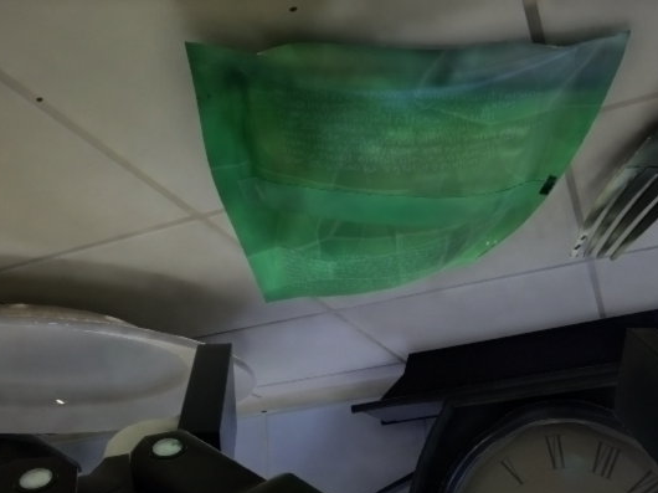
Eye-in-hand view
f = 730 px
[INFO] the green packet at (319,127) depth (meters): 0.159
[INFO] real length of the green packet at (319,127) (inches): 3.5
